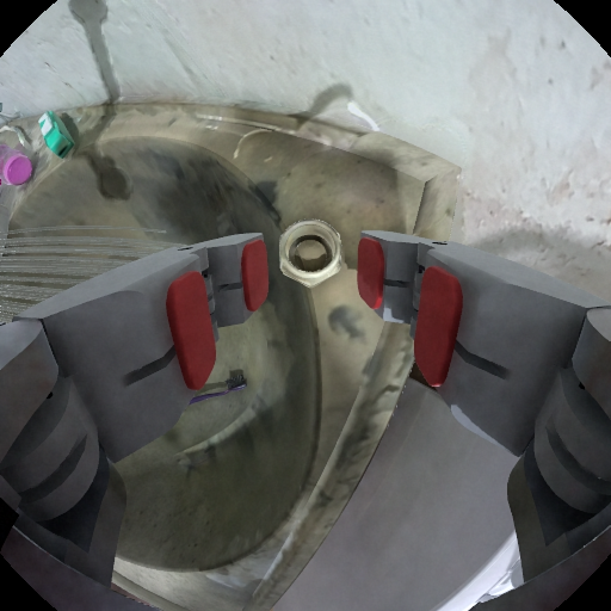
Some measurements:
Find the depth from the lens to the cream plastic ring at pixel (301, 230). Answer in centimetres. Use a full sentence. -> The cream plastic ring at pixel (301, 230) appears at a camera distance of 17.2 cm.
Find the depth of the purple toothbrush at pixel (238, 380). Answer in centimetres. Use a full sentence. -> The purple toothbrush at pixel (238, 380) appears at a camera distance of 37.1 cm.
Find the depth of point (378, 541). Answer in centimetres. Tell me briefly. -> Point (378, 541) appears at a camera distance of 30.3 cm.
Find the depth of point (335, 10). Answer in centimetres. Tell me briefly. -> Point (335, 10) appears at a camera distance of 8.0 cm.
